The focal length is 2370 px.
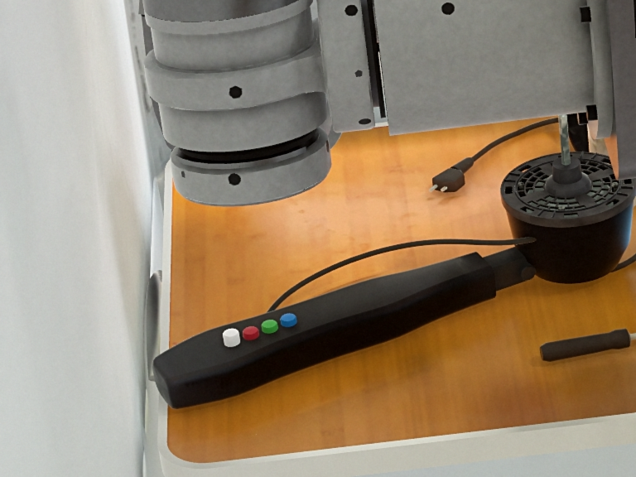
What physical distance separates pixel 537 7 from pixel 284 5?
15.5 centimetres

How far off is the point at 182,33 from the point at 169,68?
1.14 inches

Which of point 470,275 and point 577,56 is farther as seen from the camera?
point 470,275

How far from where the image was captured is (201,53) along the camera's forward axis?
1.46 m

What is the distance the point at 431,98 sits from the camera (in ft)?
4.82

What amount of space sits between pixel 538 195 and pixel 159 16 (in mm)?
816

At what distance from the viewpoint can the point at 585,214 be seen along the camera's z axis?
217.9cm

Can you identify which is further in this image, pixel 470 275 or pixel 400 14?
pixel 470 275

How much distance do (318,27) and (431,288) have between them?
708 millimetres

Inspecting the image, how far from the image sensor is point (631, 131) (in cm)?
145.8

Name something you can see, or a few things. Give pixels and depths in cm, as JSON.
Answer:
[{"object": "black handled screwdriver", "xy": [598, 339], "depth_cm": 213.1}, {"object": "black fan motor assembly", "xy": [560, 209], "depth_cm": 218.9}, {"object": "black power plug", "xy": [450, 182], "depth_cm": 241.2}]

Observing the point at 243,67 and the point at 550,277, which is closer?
the point at 243,67

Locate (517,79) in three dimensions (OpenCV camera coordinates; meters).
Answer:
(0.123, -0.098, 1.464)

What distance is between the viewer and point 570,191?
220.9cm

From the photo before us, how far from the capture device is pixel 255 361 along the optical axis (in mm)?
2133

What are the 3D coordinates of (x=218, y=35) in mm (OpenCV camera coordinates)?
(-61, -125, 1456)

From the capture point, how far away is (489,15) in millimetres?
1454

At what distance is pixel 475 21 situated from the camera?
1.45 m
